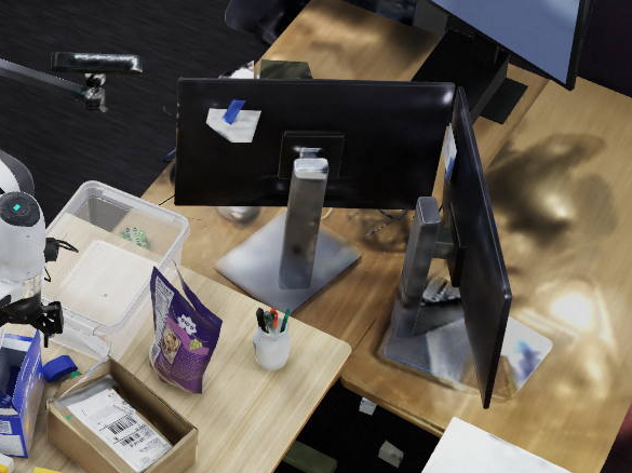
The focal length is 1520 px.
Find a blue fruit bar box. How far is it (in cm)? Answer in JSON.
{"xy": [4, 431], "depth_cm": 268.4}
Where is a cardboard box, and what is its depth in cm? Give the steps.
Pixel: (90, 429)
Edge pixels: (85, 471), (155, 392)
Span in pixels = √((155 - 85)² + (471 - 392)²) = 106 px
Actual span ≈ 18.9 cm
Depth = focal length × actual span / span in pixels = 1520 × 18.9 / 106 = 271.0 cm
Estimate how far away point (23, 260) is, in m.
2.423
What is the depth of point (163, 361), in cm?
282.1
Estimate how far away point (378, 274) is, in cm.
323.1
